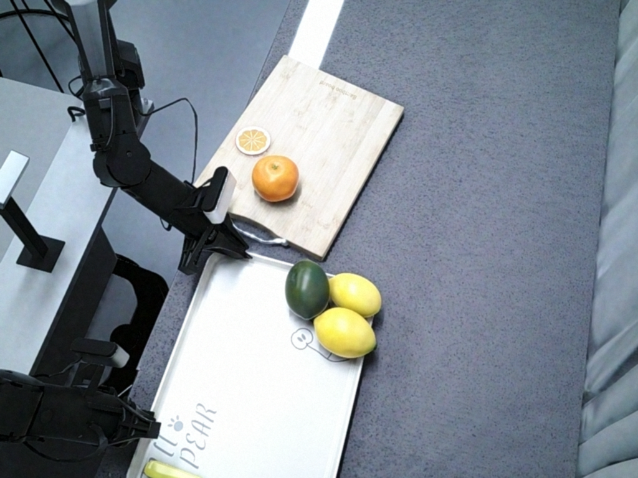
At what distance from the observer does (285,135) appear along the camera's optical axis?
107.8cm

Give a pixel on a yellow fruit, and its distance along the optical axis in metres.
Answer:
(342, 292), 0.919 metres

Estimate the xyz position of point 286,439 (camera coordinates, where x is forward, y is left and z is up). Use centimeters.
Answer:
(87.4, 4.3, -26.7)

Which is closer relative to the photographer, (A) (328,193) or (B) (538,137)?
(A) (328,193)

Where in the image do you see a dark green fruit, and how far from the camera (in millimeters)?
(300,278), 912 millimeters

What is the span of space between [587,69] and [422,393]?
70.3cm

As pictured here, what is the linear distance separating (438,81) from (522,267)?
37.6cm

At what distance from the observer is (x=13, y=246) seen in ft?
3.546

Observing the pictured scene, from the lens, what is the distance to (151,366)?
0.910 meters

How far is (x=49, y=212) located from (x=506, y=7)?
92.8cm

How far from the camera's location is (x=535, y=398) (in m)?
0.933

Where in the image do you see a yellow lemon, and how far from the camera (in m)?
[359, 337], 0.882 m

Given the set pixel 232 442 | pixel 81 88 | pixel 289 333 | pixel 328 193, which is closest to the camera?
pixel 232 442

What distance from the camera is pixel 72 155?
1.162 m

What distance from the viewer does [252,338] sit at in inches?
36.73

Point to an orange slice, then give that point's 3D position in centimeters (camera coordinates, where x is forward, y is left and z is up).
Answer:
(255, 136), at (106.8, 10.3, 16.7)

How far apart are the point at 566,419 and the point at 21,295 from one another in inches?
33.46

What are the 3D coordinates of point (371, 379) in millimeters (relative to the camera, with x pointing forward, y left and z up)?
(926, -74, -200)

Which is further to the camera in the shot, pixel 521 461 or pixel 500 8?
pixel 500 8

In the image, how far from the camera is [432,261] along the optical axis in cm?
101.6

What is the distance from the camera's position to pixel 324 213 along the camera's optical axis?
1.020m
